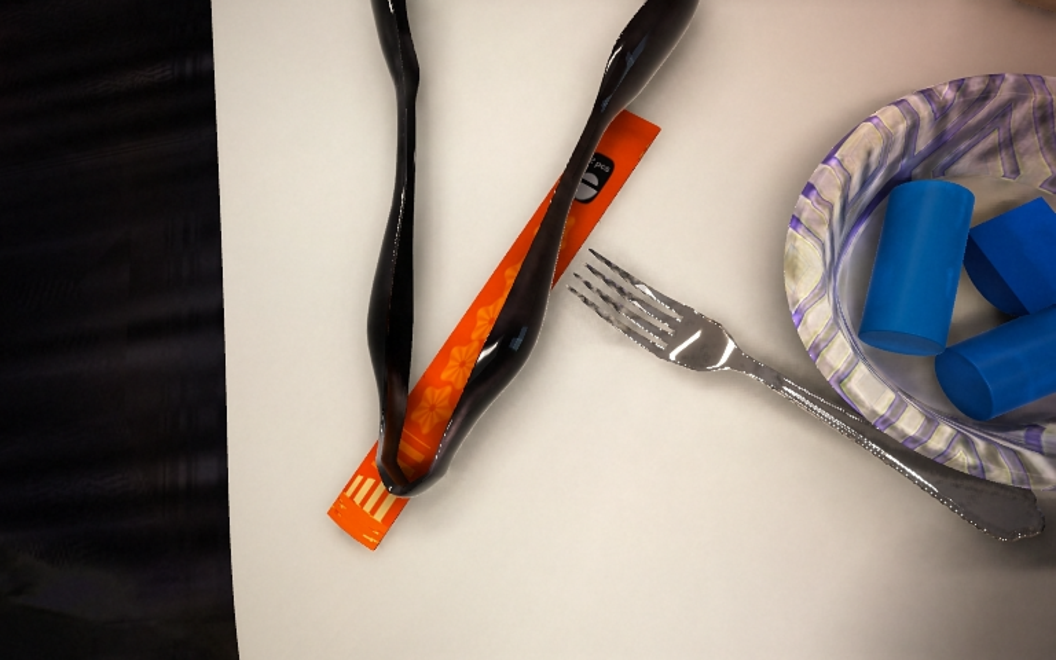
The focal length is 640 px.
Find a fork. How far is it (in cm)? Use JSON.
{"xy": [997, 502], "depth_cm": 23.4}
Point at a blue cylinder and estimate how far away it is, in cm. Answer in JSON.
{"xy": [908, 300], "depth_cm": 22.6}
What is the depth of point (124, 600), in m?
1.064
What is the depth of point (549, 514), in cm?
26.1
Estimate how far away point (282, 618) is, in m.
0.269
